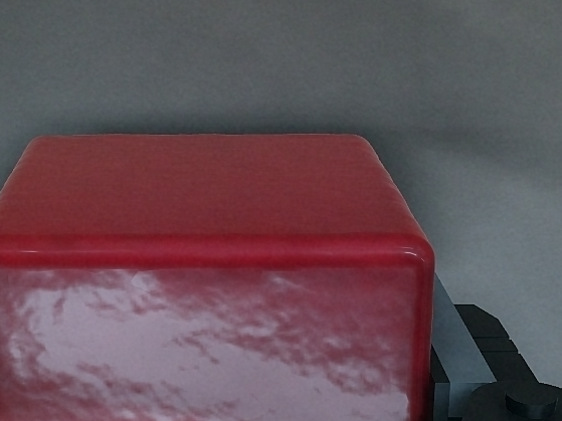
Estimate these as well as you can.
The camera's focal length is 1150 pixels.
The surface at (44,311) appears at a camera distance of 0.12 m.
The segment joining the surface at (543,243) and the surface at (410,246) has a length of 0.06 m.
Between the surface at (508,420) and the surface at (543,243), the one lying at greater depth is the surface at (543,243).
The distance from the surface at (295,227) to the surface at (227,269) is 0.01 m.
Between the surface at (469,145) and the surface at (44,311), the distance is 0.08 m.
Measured from the camera, the surface at (295,227) is 0.12 m away.
